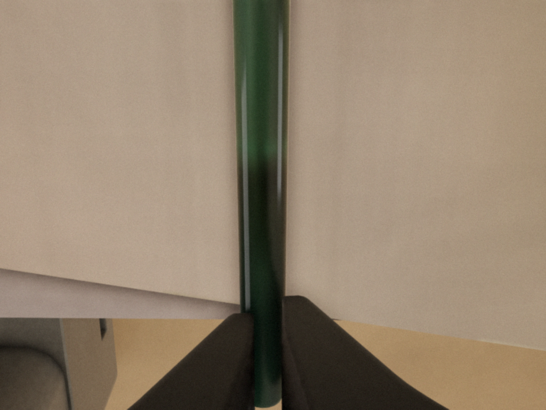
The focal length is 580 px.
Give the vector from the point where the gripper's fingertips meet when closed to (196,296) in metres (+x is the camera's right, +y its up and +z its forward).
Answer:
(-0.011, 0.005, 0.014)

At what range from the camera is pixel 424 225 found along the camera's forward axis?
0.085 metres

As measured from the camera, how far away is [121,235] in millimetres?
85

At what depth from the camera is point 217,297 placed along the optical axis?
0.089 m

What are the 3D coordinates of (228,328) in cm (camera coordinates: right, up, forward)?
(-0.5, -1.4, 6.4)

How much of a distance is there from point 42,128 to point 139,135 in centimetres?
1.3

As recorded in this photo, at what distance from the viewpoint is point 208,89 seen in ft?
0.254

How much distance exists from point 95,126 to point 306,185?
3.0 cm

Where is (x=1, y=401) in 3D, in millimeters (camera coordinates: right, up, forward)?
(-279, -201, 597)

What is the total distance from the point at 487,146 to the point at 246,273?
38 mm

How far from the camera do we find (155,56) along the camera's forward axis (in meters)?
0.076

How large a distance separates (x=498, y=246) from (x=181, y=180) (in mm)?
47

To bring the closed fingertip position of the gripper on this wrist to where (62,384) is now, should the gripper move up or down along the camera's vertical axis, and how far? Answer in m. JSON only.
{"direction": "down", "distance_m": 0.193}

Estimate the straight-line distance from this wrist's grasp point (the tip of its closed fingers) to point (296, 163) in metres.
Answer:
0.025

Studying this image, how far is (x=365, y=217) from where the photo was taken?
0.084 metres

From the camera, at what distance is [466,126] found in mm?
79

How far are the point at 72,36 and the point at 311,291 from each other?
0.161 feet

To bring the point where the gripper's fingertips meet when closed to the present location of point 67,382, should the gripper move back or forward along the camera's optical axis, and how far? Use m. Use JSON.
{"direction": "forward", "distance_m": 0.621}

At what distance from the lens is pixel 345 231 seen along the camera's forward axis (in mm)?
85

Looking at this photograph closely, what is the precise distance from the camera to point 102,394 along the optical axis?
2.740 ft

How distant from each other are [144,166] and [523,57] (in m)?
0.053

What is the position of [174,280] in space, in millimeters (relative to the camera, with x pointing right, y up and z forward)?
(-15, -11, 88)
